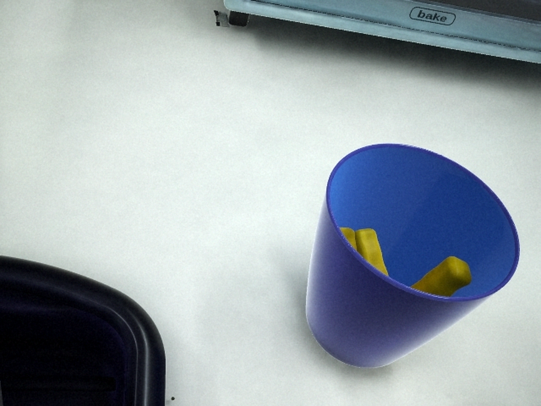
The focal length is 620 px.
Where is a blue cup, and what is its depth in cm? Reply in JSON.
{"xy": [352, 321], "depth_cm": 24.1}
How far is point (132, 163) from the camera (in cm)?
32.9
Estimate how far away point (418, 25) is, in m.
0.416
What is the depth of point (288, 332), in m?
0.282
